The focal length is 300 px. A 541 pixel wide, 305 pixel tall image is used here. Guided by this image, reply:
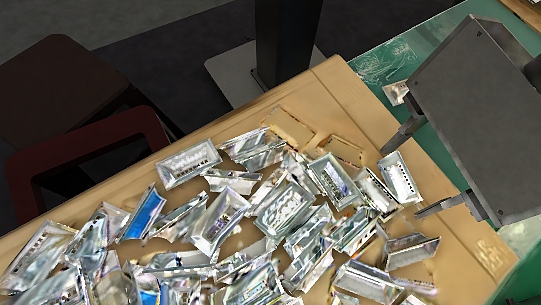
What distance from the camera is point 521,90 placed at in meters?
0.18

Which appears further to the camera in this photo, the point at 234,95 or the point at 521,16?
the point at 234,95

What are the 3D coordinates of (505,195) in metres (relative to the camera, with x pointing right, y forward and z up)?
(0.179, 0.205, -0.033)

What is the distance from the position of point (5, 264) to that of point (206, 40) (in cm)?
122.3

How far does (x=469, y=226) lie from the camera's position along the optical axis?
332 millimetres

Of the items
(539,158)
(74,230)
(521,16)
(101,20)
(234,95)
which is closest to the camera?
(539,158)

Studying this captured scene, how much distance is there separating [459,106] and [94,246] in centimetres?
35.9

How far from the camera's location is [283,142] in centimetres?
33.8

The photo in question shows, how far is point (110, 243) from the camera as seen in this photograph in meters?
0.32

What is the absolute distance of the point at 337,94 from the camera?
399 mm

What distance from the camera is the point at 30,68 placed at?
80.1 centimetres

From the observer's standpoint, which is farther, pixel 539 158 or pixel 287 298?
pixel 287 298

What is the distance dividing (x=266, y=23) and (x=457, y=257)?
0.82m

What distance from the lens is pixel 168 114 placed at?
1224mm

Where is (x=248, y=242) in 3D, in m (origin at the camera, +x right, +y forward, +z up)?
(-0.020, 0.326, -0.094)

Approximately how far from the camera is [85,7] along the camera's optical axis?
142.3cm

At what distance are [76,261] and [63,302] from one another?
35 mm

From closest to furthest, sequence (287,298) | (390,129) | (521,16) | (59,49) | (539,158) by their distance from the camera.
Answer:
(539,158) → (287,298) → (390,129) → (521,16) → (59,49)

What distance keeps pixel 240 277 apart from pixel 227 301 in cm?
2.7

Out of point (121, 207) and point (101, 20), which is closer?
point (121, 207)

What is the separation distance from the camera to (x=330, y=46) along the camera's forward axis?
138.2 centimetres

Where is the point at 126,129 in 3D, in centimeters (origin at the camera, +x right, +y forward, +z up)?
(-31.9, 72.0, 5.6)

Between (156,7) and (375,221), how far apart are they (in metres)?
1.50
